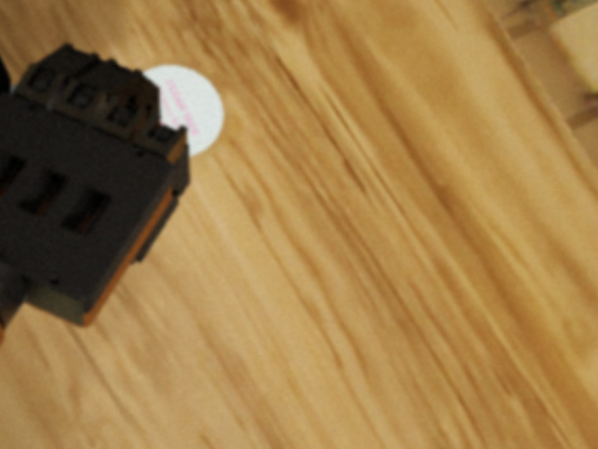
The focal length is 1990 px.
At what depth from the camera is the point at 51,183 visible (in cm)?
124.8

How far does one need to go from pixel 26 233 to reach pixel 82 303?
0.059m

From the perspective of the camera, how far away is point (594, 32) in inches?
91.38

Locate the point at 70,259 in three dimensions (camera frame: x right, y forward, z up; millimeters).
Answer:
(-138, 1201, -21)

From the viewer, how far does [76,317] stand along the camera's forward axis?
47.42 inches

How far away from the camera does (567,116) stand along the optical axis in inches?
89.74

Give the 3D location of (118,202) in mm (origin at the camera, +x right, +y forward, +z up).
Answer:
(-112, 1229, 14)

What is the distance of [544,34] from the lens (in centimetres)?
230.5

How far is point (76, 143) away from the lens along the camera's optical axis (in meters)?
1.253

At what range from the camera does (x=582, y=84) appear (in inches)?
90.21

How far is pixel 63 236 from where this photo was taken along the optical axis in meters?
1.211

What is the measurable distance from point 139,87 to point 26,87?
9.5cm

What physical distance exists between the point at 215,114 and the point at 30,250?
0.333 metres

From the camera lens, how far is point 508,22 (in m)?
2.325

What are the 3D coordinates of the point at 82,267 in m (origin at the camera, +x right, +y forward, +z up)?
(-0.131, 1.199, -0.026)
